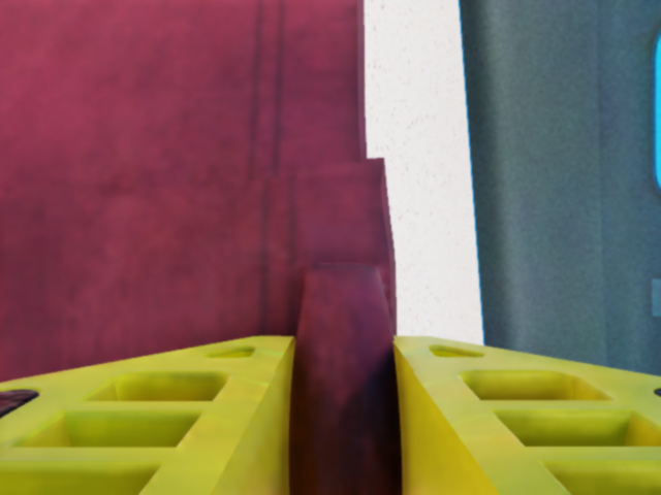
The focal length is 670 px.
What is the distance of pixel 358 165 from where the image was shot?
0.109 metres

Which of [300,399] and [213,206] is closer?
[300,399]

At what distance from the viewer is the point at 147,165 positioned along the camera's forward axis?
115 mm

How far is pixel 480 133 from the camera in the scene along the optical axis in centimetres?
57.5

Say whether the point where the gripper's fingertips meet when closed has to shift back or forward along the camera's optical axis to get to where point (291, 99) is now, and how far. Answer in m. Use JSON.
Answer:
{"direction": "forward", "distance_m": 0.027}

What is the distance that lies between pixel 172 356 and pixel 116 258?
44 mm

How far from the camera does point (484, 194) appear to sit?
1.938 feet

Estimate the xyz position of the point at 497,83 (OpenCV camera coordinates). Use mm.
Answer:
(138, -136, 553)

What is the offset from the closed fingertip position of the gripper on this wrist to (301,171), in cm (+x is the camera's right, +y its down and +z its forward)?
(-0.6, -3.0, 1.9)

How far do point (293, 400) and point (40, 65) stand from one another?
0.277 ft

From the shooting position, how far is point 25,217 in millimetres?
115

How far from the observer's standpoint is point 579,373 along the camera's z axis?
64 mm

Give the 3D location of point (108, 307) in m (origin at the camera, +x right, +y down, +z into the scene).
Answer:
(-0.036, 0.010, 0.109)

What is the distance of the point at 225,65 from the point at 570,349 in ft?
1.753

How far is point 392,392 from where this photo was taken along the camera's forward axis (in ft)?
0.247

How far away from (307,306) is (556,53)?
495 millimetres

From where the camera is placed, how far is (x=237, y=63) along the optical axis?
0.120 metres

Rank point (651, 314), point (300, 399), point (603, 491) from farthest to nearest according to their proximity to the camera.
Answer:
point (651, 314)
point (300, 399)
point (603, 491)

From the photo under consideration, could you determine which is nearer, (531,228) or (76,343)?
(76,343)

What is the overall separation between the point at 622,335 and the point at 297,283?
0.527 meters

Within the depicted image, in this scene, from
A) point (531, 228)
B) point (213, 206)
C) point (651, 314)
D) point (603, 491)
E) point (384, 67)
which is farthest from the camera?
point (531, 228)

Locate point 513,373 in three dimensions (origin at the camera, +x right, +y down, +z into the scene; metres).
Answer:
(0.018, 0.012, 0.065)

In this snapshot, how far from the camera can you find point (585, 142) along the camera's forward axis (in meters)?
0.525

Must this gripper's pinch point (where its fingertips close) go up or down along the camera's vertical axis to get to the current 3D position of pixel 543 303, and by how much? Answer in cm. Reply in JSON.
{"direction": "down", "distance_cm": 3.2}

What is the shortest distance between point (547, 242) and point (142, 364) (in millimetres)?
541

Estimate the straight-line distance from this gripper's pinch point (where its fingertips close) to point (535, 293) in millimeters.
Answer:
533

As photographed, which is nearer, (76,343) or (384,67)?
(76,343)
